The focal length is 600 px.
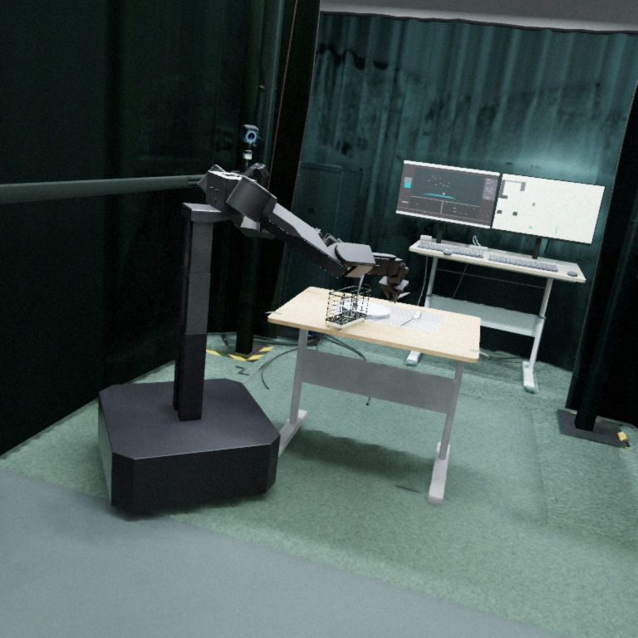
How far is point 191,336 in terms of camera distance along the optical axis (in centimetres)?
216.6

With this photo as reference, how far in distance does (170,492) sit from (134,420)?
31.8 centimetres

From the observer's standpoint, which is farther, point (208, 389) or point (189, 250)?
point (208, 389)

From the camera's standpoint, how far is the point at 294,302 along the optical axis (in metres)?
2.526

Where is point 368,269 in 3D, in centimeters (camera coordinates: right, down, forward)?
(17.6, -17.6, 212.2)

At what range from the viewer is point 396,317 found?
248.5 centimetres

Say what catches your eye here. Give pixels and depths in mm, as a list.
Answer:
- black wire basket (359, 317): 2315 mm

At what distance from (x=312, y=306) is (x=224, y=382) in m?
0.535

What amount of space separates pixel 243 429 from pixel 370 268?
2.527 ft

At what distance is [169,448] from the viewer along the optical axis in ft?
6.771

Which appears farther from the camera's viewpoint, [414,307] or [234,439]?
[414,307]

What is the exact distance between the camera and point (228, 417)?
2.334 meters

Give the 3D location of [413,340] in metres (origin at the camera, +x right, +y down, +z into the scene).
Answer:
(0.352, 0.079, 2.226)

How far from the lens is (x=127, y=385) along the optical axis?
8.211 ft

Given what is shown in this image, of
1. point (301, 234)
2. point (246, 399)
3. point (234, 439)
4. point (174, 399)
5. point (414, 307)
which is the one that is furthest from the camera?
point (414, 307)

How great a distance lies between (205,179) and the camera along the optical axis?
225.5 centimetres

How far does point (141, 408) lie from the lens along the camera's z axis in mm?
2319

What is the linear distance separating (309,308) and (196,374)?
21.42 inches
